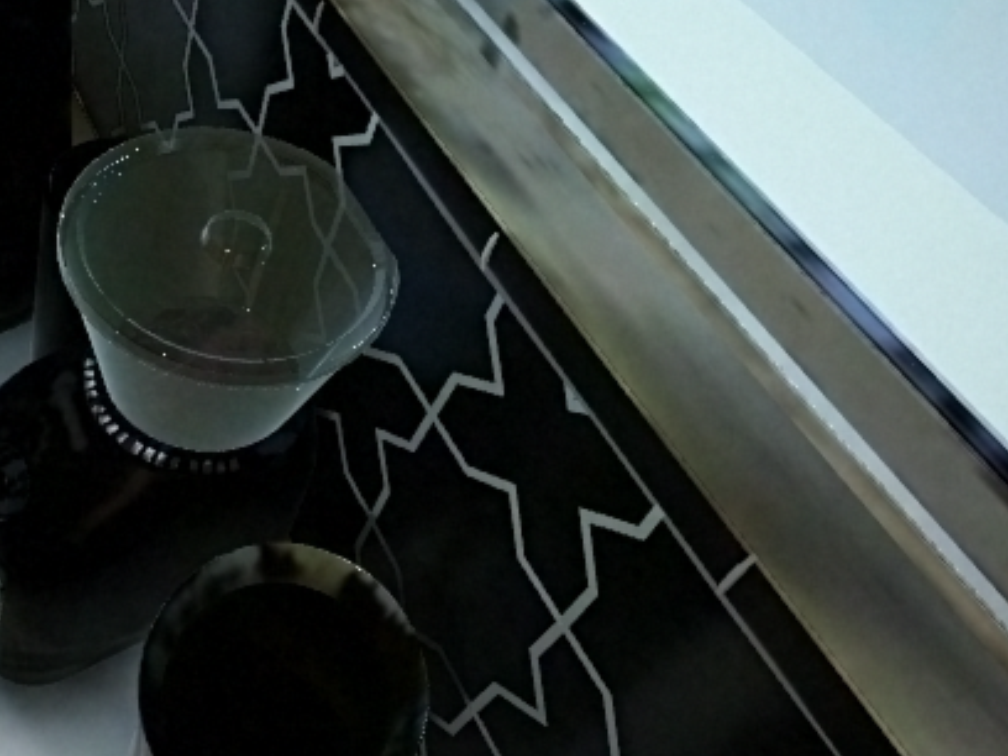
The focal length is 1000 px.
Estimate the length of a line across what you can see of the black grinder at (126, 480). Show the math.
Physical span ≈ 31.8 cm
Edge pixels: (34, 686), (279, 141)
Span in pixels = √((279 - 34)² + (686 - 141)²) = 598 px
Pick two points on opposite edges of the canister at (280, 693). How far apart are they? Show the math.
Physical span ≈ 12.0 cm
Edge pixels: (138, 693), (429, 693)
Span in pixels = 429 - 138 = 291 px
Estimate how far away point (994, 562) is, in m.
0.326
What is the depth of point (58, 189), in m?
0.538
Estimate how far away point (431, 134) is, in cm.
43.8
